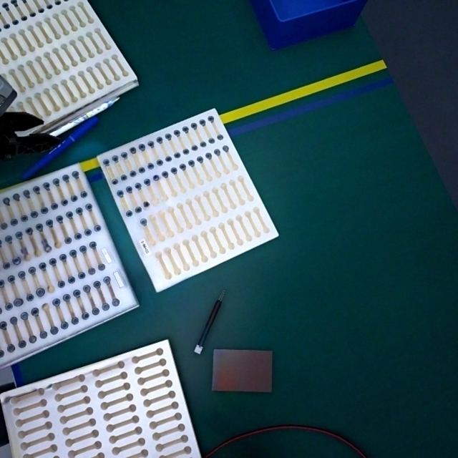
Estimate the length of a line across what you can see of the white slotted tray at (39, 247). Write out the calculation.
True size ≈ 24.3 cm
Edge pixels: (9, 189), (69, 336)
Apparent size = √((69 − 9)² + (336 − 189)²) = 159 px
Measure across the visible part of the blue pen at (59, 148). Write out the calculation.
True size ≈ 11.9 cm
Edge pixels: (39, 165), (97, 118)
Apparent size = √((97 − 39)² + (165 − 118)²) = 75 px
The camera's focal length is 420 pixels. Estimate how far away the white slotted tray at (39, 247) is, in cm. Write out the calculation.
Depth = focal length × true size / apparent size = 420 × 24.3 / 159 = 64.2 cm
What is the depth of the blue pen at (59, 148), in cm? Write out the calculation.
Depth = focal length × true size / apparent size = 420 × 11.9 / 75 = 66.6 cm
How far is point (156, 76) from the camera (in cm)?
71.5
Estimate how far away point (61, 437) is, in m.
0.58
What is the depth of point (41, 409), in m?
0.58
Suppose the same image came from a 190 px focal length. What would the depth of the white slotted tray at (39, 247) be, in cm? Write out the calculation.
Depth = focal length × true size / apparent size = 190 × 24.3 / 159 = 29.0 cm
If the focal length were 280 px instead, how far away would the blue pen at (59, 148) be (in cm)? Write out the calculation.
Depth = focal length × true size / apparent size = 280 × 11.9 / 75 = 44.4 cm
